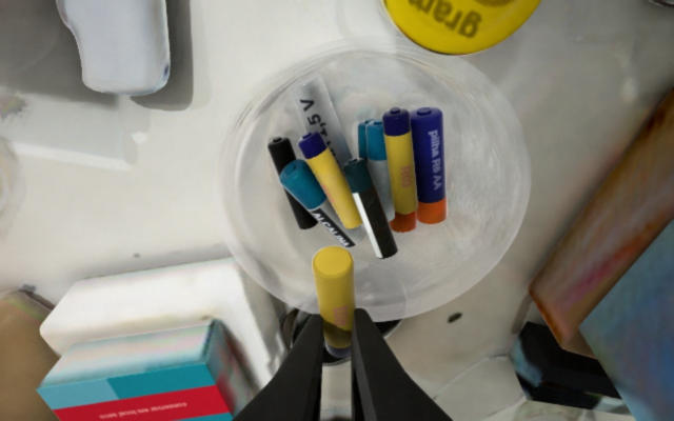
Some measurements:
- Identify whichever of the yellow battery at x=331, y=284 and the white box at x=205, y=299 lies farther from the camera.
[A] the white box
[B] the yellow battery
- A
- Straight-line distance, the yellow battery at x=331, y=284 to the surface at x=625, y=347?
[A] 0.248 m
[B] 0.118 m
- B
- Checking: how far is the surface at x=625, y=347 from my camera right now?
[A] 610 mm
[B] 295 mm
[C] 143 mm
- C
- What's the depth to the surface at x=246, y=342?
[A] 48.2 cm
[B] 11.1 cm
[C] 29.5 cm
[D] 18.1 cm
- D
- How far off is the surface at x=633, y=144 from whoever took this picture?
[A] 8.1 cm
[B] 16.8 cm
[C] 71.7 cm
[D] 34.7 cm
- B
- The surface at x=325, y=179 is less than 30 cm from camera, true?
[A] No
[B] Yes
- B
